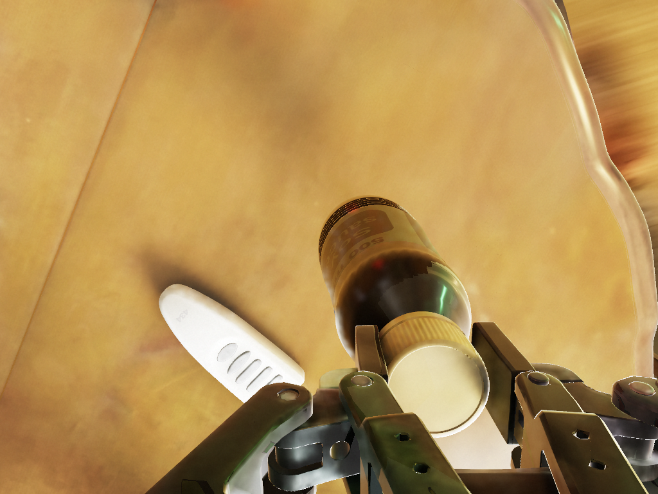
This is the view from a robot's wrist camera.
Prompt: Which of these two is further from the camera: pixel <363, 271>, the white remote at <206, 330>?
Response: The white remote at <206, 330>.

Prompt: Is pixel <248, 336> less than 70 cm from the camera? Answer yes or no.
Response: Yes.

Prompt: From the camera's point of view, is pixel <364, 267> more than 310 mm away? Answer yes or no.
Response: No.

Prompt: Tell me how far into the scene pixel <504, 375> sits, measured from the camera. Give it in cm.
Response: 13.7 cm.

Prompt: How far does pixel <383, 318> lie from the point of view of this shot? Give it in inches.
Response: 6.9 in.

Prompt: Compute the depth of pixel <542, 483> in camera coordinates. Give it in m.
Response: 0.089 m.

